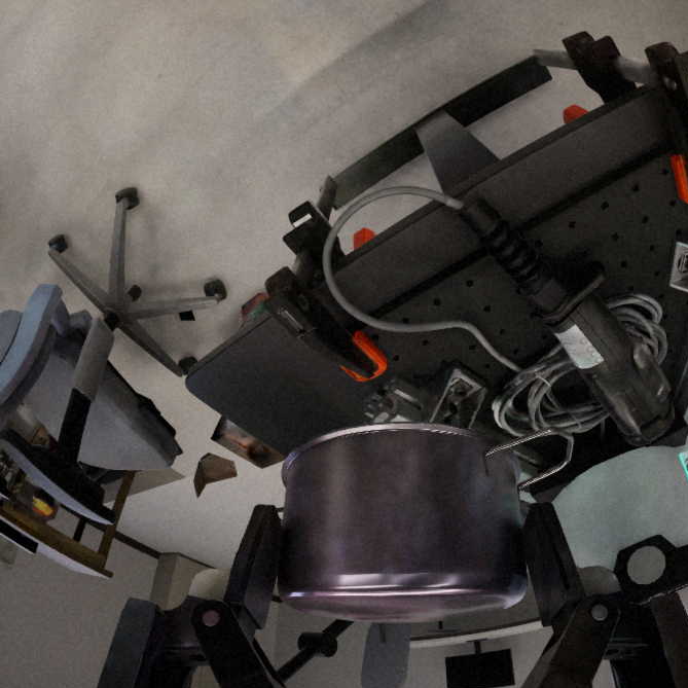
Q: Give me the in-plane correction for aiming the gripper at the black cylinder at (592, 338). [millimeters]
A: Right: 123 millimetres, up: 6 millimetres
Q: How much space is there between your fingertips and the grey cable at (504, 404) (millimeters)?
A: 181 millimetres
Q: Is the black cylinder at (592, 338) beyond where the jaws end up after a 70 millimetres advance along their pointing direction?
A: Yes
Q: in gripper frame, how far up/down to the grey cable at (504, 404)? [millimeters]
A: Down: 68 millimetres
